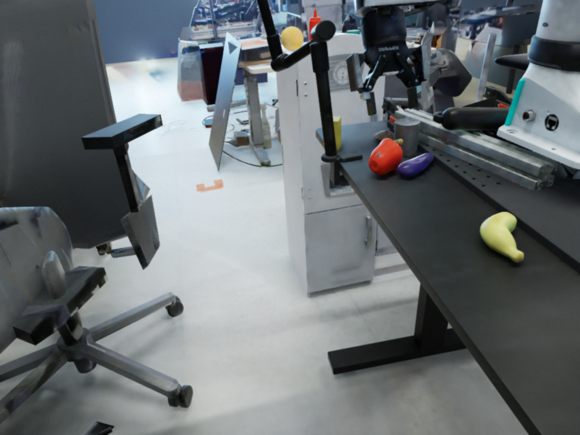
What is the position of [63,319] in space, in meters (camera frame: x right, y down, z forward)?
(-0.518, 0.233, 0.949)

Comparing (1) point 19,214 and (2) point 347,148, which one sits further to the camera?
(1) point 19,214

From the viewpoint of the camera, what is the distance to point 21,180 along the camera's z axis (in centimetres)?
111.9

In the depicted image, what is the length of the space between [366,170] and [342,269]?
790mm

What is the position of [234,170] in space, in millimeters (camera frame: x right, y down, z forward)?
(-340, -292, 2553)

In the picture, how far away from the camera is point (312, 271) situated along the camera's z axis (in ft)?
4.733

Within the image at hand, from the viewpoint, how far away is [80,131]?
40.27 inches

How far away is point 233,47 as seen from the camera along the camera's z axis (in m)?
2.414

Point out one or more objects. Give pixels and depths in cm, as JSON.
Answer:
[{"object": "yellow toy banana", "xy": [498, 234], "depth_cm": 49.4}, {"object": "red toy pepper", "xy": [389, 149], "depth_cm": 69.0}, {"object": "yellow ball", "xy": [292, 42], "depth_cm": 119.8}, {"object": "toy freezer door", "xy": [329, 244], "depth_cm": 140.5}, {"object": "purple toy eggplant", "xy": [406, 169], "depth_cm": 68.3}, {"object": "black cylindrical handle", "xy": [455, 117], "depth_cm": 69.1}]

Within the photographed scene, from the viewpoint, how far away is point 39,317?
91.7 centimetres

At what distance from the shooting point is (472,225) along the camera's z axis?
0.562 meters

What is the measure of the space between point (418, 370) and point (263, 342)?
48.1 cm

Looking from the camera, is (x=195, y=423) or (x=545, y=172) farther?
(x=195, y=423)

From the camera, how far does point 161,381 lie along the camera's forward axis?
1.109 m

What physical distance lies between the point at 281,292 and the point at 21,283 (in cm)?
85.0

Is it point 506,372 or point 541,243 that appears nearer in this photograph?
point 506,372

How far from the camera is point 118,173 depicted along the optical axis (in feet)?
3.314

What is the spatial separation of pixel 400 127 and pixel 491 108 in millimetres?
153
